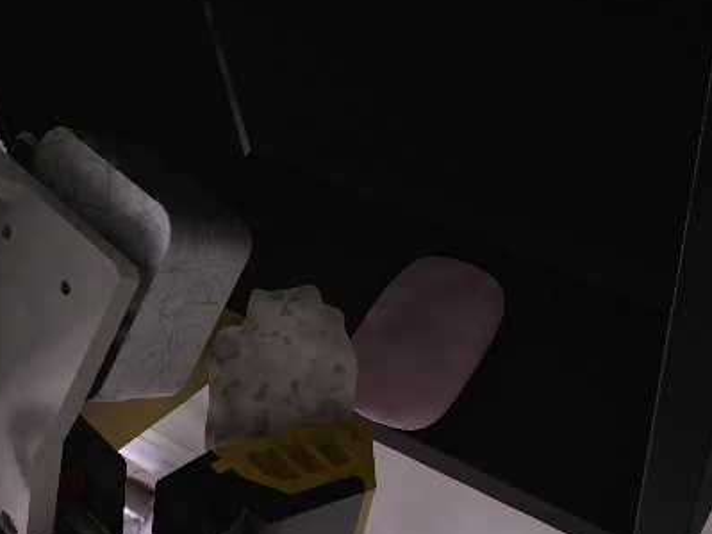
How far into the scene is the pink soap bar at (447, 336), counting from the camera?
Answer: Around 37.8cm
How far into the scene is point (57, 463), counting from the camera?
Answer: Around 20.8cm
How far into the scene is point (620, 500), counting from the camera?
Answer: Around 34.6cm
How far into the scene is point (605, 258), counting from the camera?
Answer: Around 38.7cm
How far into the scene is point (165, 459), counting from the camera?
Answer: Around 82.0cm
